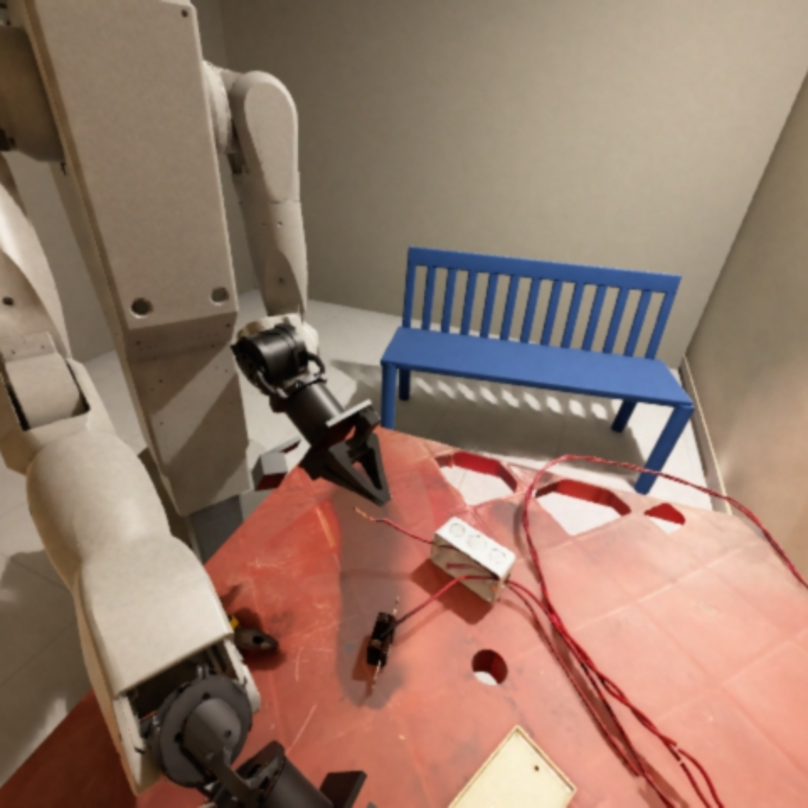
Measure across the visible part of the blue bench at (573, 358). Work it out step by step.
Real size ≈ 126.1 cm
Edge pixels: (395, 330), (673, 374)
Size in the image = √((673 − 395)² + (374 − 330)²) = 281 px
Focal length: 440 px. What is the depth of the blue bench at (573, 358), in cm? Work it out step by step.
Distance from the camera = focal length × real size ÷ size in the image = 440 × 126.1 ÷ 281 = 197.5 cm
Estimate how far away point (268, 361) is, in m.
0.497
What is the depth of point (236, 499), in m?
1.072
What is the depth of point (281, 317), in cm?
56.9
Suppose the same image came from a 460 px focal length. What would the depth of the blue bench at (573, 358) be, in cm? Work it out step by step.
Distance from the camera = focal length × real size ÷ size in the image = 460 × 126.1 ÷ 281 = 206.4 cm
